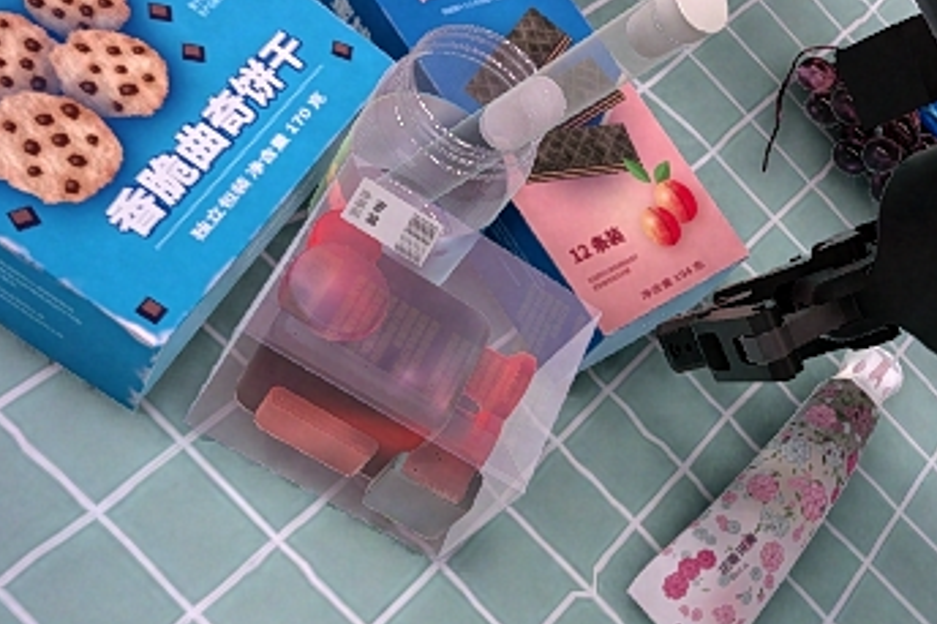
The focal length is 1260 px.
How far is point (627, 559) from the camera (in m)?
0.527
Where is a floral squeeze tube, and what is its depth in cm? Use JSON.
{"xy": [744, 551], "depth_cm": 53.6}
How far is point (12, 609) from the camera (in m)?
0.404
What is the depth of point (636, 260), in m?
0.530
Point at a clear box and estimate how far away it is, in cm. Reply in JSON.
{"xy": [347, 404], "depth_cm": 40.9}
